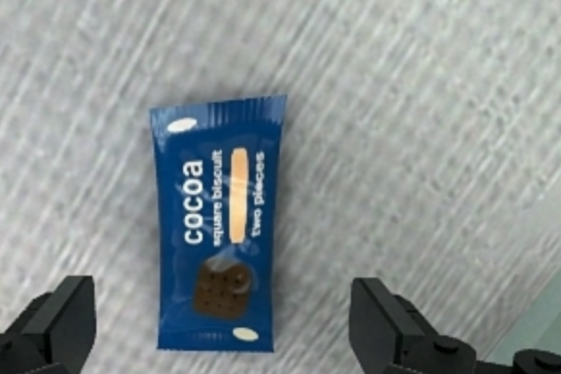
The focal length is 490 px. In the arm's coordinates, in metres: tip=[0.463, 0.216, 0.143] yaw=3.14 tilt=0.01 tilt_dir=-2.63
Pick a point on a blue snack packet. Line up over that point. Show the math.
Blue snack packet: at (222, 241)
Going straight down, the gripper lands at: (221, 241)
Error right in the picture ~ 0.000 m
Error up in the picture ~ 0.000 m
Picture right, in the arm's axes = (cos(yaw), sin(yaw)) = (cos(3.14), sin(3.14)) = (-1.000, 0.002)
Picture up, in the arm's axes = (-sin(yaw), cos(yaw)) = (-0.002, -1.000)
Move = error right * picture right + error up * picture up = 0.000 * (-1.000, 0.002) + 0.000 * (-0.002, -1.000) = (0.000, 0.000) m
Target = tip + move = (0.463, 0.216) + (0.000, 0.000) = (0.463, 0.216) m
Length of the move = sqrt(0.000**2 + 0.000**2) = 0.000 m
Lined up before the move (within 0.02 m)? 0.000 < 0.02, so yes
